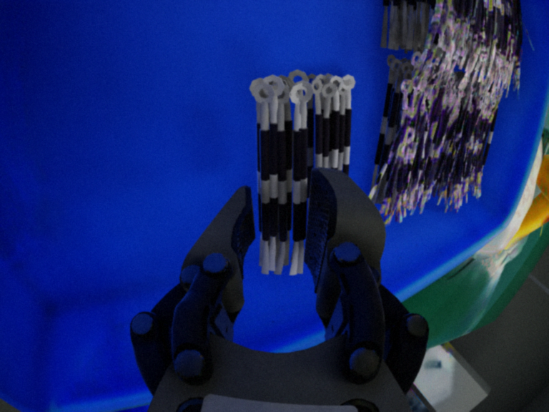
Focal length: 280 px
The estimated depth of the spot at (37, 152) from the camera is 9.9 centimeters.
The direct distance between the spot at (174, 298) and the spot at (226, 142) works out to 8.3 centimeters.
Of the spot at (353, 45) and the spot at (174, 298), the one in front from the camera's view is the spot at (174, 298).
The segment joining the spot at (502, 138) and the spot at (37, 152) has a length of 35.2 centimeters.
